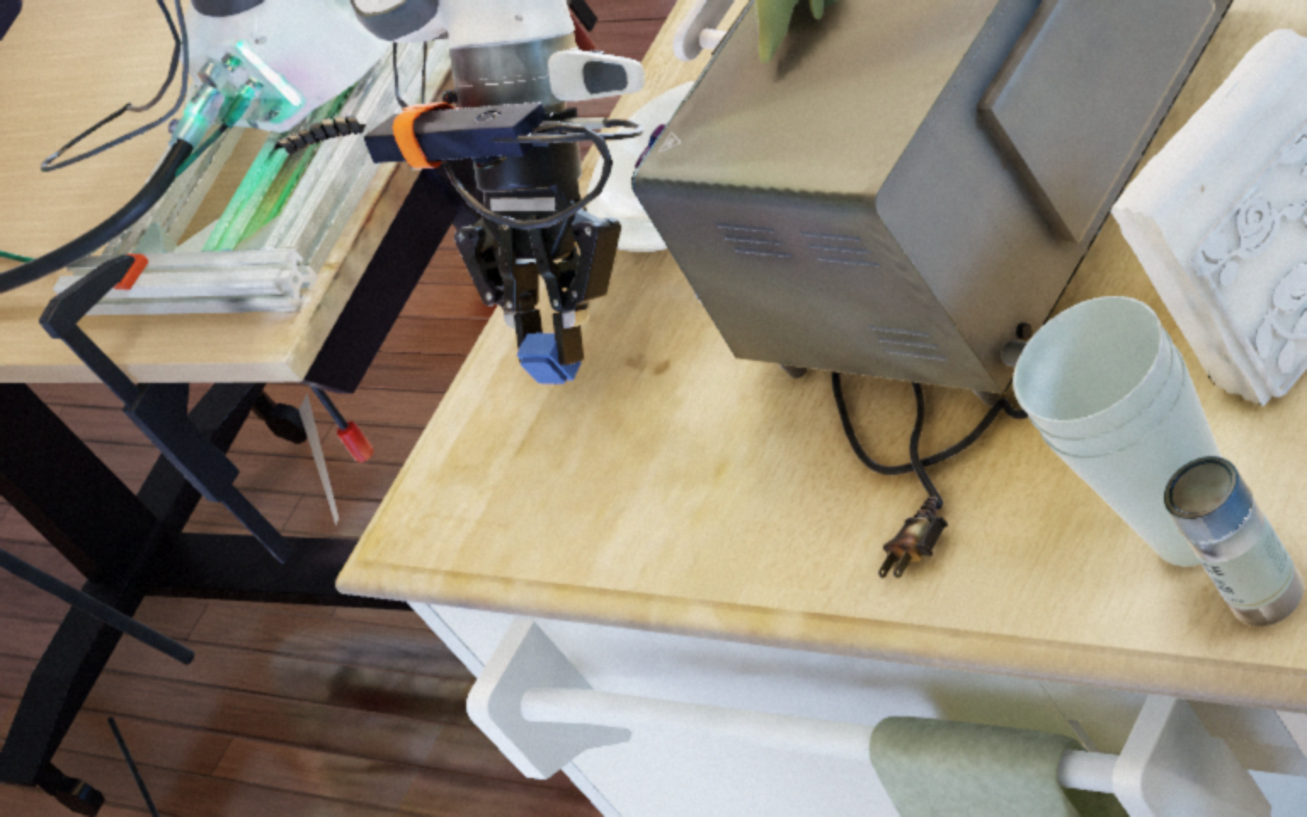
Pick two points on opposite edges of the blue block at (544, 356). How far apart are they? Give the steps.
Real size: about 4.3 cm
Endpoints: (526, 338), (569, 381)
Size in the image = sqrt((569 - 526)^2 + (381 - 338)^2) = 61 px
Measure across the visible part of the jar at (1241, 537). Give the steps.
Real size: about 4.3 cm
Endpoints: (1201, 561), (1269, 521)
Size in the image = sqrt((1269 - 1201)^2 + (561 - 521)^2) = 79 px
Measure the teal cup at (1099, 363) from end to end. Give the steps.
Real size: about 9.0 cm
Endpoints: (1019, 404), (1163, 331)
Size in the image = sqrt((1163 - 1019)^2 + (404 - 331)^2) = 161 px
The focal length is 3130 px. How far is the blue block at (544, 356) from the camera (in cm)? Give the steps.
Distance = focal length * real size / size in the image = 3130 * 4.3 / 61 = 220.6 cm
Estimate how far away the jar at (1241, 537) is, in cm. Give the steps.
Distance = focal length * real size / size in the image = 3130 * 4.3 / 79 = 170.4 cm
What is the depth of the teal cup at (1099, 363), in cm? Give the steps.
Distance = focal length * real size / size in the image = 3130 * 9.0 / 161 = 175.0 cm
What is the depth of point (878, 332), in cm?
197.8
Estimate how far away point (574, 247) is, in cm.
219.2
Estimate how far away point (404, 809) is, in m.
3.438
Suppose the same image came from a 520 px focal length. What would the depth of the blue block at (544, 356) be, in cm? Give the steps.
Distance = focal length * real size / size in the image = 520 * 4.3 / 61 = 36.7 cm
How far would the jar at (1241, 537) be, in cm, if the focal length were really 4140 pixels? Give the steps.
Distance = focal length * real size / size in the image = 4140 * 4.3 / 79 = 225.3 cm
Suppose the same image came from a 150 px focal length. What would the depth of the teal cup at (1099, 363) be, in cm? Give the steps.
Distance = focal length * real size / size in the image = 150 * 9.0 / 161 = 8.4 cm
